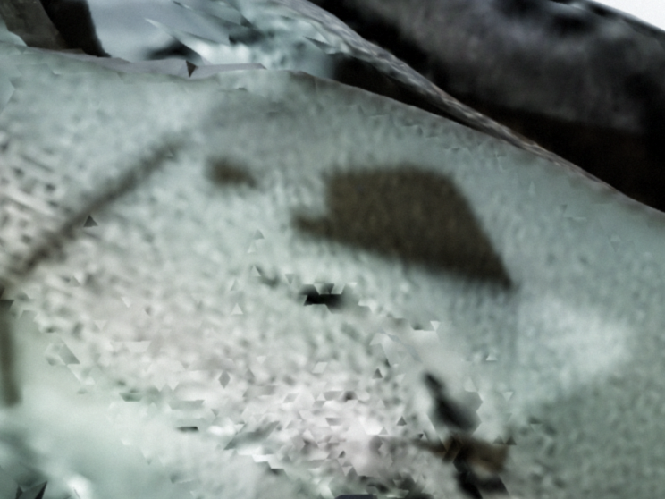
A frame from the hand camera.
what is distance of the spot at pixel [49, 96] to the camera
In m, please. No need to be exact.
Approximately 0.17 m.

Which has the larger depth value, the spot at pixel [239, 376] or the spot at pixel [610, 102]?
Looks like the spot at pixel [610, 102].

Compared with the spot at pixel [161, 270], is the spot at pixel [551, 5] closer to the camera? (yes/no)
no

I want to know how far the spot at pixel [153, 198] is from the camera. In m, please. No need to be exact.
0.18 m from the camera.

